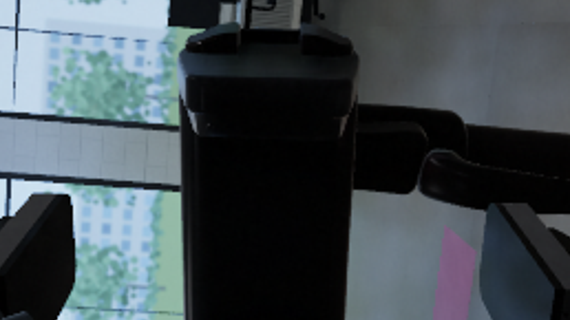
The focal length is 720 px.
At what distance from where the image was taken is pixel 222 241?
162 mm

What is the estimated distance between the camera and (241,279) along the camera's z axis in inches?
6.51

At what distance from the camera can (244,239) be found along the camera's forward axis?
0.162m

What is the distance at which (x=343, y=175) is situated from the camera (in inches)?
6.23

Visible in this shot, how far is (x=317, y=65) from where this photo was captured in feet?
0.462

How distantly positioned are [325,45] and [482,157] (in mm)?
82

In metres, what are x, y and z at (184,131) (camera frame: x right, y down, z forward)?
(-0.022, -0.006, 0.155)

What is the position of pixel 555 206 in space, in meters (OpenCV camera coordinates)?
(0.071, 0.012, 0.193)

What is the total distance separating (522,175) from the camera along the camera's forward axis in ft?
0.622

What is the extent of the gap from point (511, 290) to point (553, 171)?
3.53 inches

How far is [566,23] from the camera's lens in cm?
188.6

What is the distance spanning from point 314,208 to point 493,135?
7.8 centimetres

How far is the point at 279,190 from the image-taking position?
0.158 meters

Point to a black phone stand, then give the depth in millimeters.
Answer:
(268, 155), 155 millimeters

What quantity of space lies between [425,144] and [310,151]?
0.053 m
